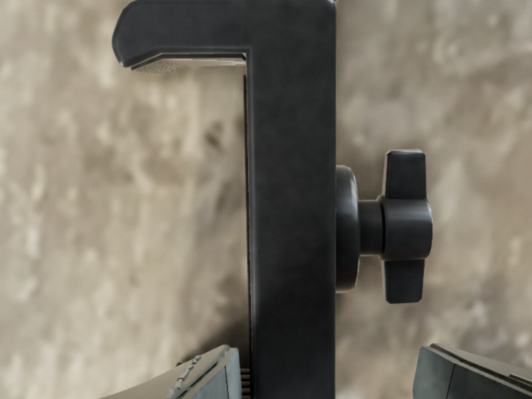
1. How far must the jaws travel forward to reach the level of the spot at pixel (34, 210) in centimetres? Say it as you would aloud.
Three centimetres.
2. Determine if the end effector, advanced 3 centimetres along its pointing direction, would still be short of the small black wing screw located at (409, 234).
No.
3. Tell me the sideways distance I'd have to cover to line up with the spot at pixel (34, 210). [centimetres] Say it as you would aloud.
Left six centimetres.
